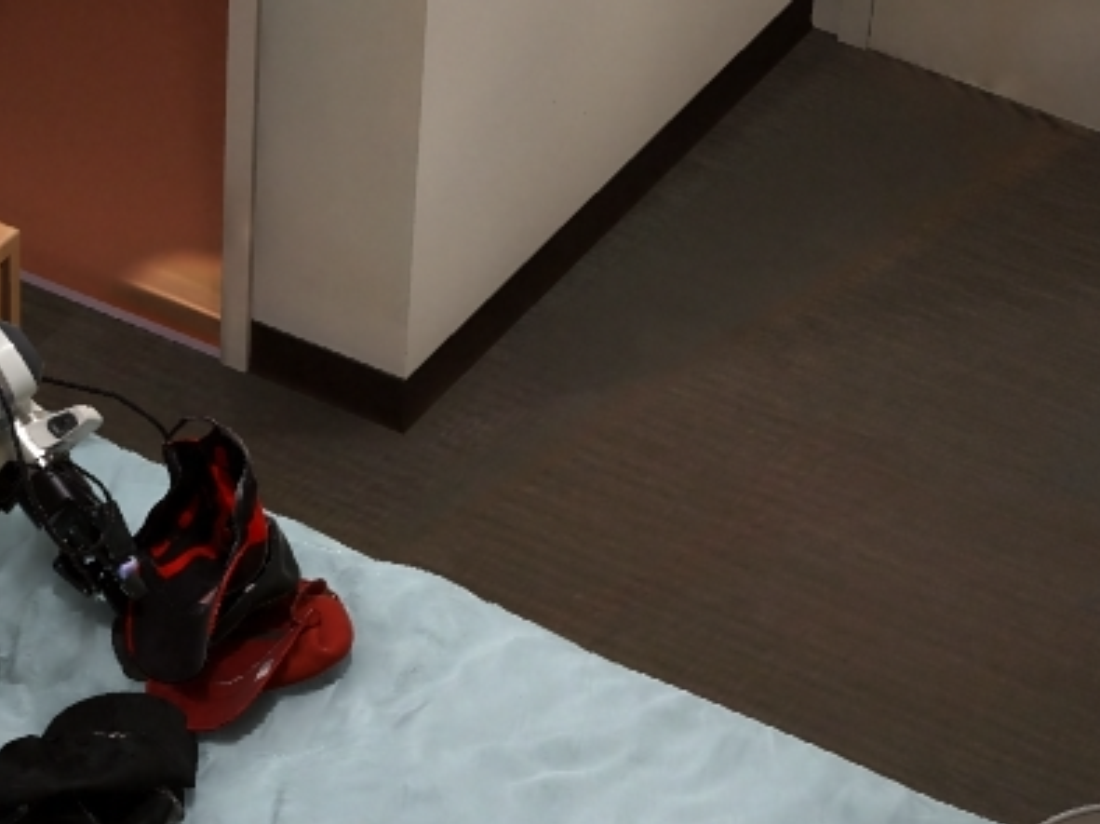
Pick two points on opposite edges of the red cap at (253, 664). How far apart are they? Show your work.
Physical span ≈ 21.4 cm
Edge pixels: (181, 712), (343, 606)
Span in the image = √((343 − 181)² + (712 − 606)²) = 194 px
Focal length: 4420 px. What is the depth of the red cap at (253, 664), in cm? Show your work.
Distance from the camera = focal length × physical span / span in the image = 4420 × 21.4 / 194 = 487.6 cm
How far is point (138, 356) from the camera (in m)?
6.474
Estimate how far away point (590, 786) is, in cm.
462.6
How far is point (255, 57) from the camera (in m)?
6.111
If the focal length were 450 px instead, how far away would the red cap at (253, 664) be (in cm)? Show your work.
Distance from the camera = focal length × physical span / span in the image = 450 × 21.4 / 194 = 49.6 cm
